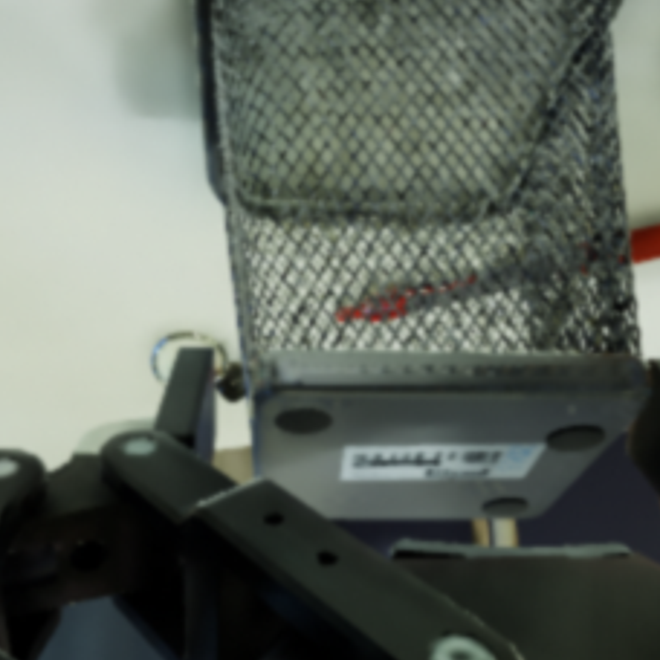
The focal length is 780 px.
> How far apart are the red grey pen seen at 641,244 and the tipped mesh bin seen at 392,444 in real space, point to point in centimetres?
15.5 centimetres
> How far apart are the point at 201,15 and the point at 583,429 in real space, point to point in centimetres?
12.7 centimetres
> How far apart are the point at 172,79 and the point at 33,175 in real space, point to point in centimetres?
6.0 centimetres
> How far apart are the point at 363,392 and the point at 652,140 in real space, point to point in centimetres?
15.3 centimetres
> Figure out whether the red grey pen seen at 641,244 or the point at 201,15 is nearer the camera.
the point at 201,15
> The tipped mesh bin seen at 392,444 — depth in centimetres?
14.6 centimetres
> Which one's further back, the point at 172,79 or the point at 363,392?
the point at 172,79
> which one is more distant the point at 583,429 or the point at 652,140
the point at 652,140
